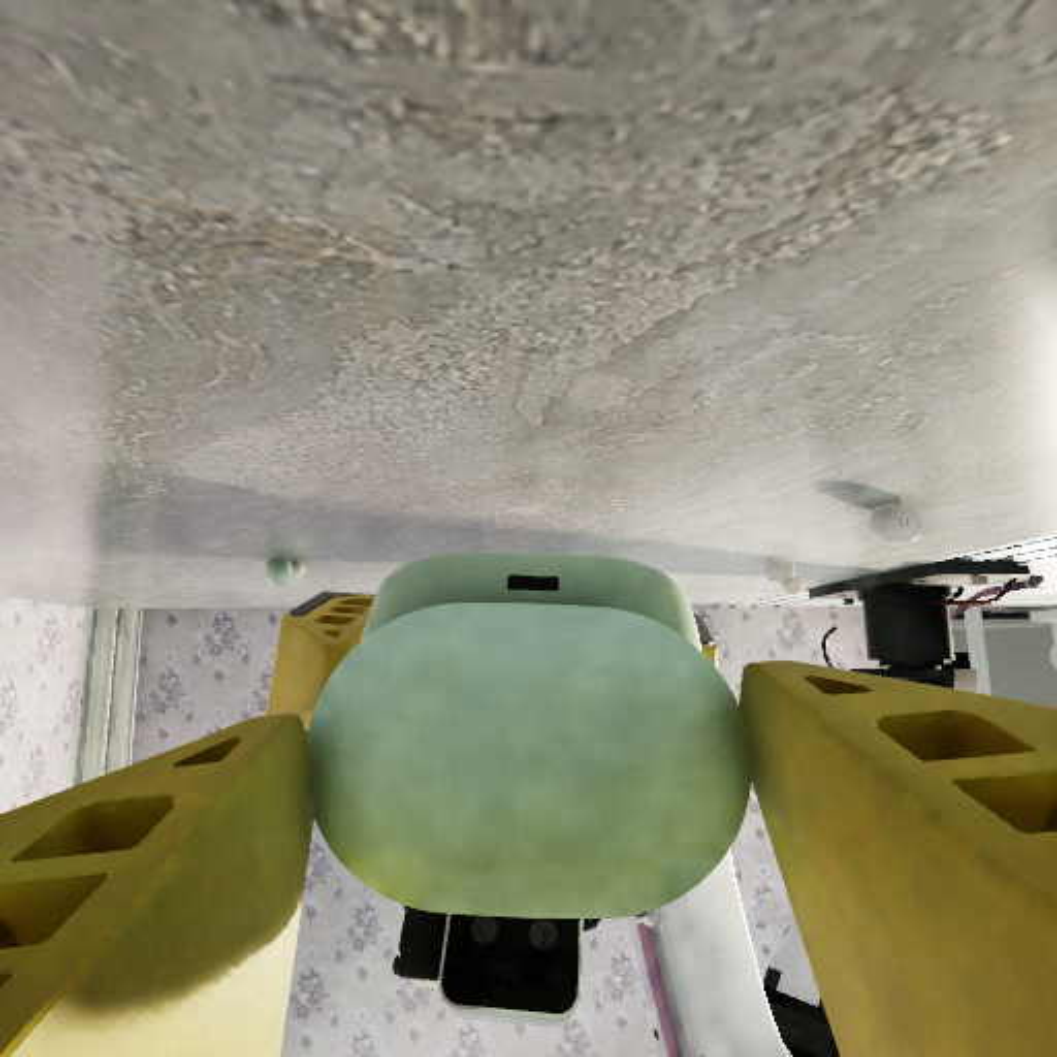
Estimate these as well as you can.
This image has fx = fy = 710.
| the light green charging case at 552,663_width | 58 mm |
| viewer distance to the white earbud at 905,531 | 293 mm |
